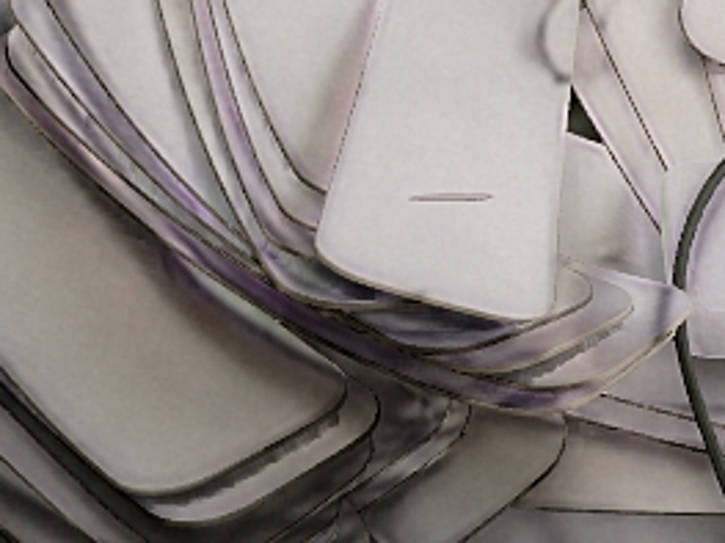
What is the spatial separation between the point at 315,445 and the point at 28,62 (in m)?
0.186

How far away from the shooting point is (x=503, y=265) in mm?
508

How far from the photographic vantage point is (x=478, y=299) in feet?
1.590

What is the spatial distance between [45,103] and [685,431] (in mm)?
235

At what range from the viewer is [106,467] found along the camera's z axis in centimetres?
46.0

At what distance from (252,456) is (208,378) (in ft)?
0.136

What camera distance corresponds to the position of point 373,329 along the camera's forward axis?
0.483 metres

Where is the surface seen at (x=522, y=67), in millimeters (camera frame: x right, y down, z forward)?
(58, -74, 609)

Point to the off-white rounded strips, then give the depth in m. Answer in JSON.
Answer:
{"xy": [186, 417], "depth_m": 0.475}

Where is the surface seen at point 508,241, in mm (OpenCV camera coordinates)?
(45, -9, 522)

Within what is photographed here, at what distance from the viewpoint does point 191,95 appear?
57.2cm

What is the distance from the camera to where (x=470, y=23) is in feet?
2.047

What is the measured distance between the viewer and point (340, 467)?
0.501m

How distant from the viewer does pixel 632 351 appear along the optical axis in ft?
1.549

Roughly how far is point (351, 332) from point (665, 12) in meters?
0.219
